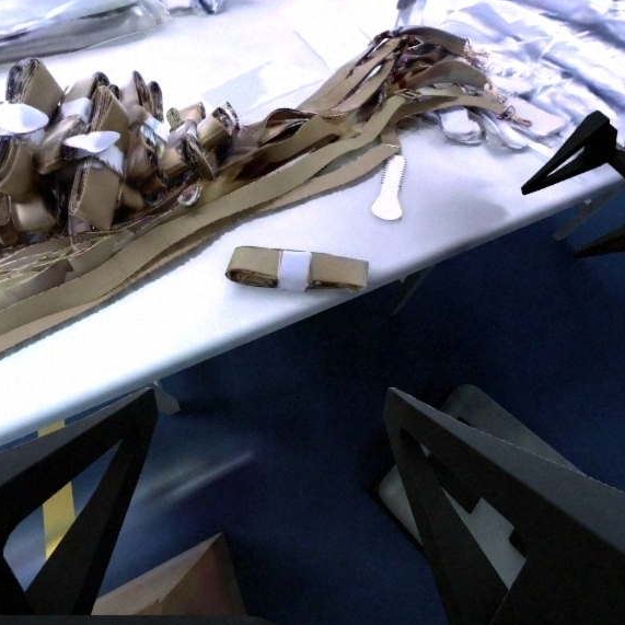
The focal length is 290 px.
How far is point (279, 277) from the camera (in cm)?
38.6
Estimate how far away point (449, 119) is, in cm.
58.4
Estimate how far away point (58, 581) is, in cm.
7.4
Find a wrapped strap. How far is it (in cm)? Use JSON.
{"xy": [36, 97], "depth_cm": 37.5}
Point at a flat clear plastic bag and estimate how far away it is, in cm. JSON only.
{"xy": [263, 92], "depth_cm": 67.5}
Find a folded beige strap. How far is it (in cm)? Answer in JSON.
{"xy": [344, 270], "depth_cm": 39.6}
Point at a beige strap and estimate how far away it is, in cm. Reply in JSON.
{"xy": [142, 251], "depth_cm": 41.6}
